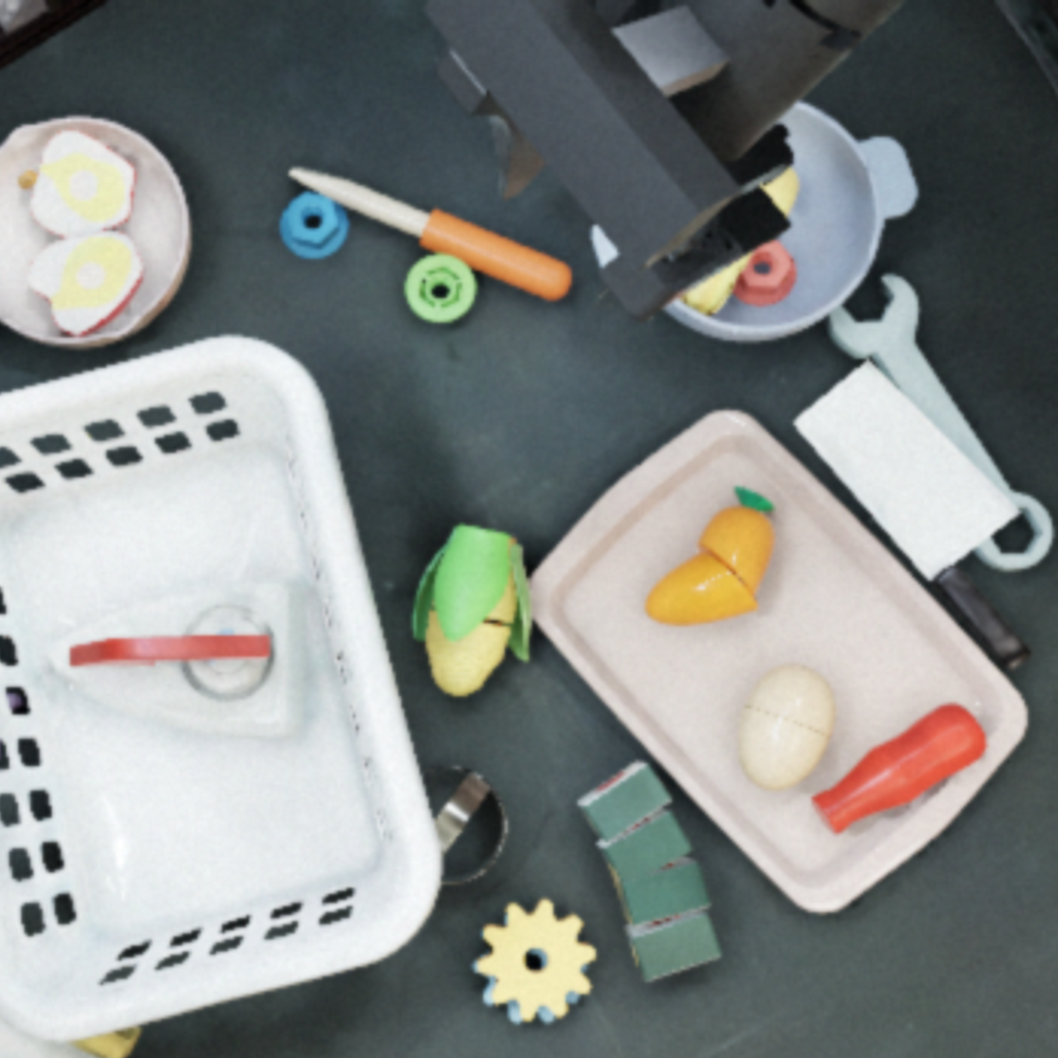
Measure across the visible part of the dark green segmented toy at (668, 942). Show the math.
Actual size ≈ 3.9 cm
Opposite edges: (634, 954), (714, 927)
Size in pixels = √((714 - 634)² + (954 - 927)²) = 84 px
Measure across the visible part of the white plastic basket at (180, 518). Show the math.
Actual size ≈ 27.3 cm
Opposite edges: (67, 377), (229, 1000)
Size in pixels = √((229 - 67)² + (1000 - 377)²) = 644 px
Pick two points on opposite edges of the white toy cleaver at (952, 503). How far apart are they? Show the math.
Actual size ≈ 5.1 cm
Opposite edges: (903, 547), (984, 476)
Size in pixels = √((984 - 903)² + (547 - 476)²) = 108 px
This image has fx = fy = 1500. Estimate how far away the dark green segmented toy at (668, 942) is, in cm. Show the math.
Distance from the camera = focal length · actual size / size in pixels = 1500 · 3.9 / 84 = 69.6 cm
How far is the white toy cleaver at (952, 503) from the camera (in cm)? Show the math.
Distance from the camera = focal length · actual size / size in pixels = 1500 · 5.1 / 108 = 70.8 cm
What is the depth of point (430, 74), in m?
0.788
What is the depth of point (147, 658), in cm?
67.0
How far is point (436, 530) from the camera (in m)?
0.756
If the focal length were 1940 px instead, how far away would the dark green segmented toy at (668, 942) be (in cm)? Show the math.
Distance from the camera = focal length · actual size / size in pixels = 1940 · 3.9 / 84 = 90.1 cm
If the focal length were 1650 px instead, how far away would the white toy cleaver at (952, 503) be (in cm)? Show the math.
Distance from the camera = focal length · actual size / size in pixels = 1650 · 5.1 / 108 = 77.9 cm
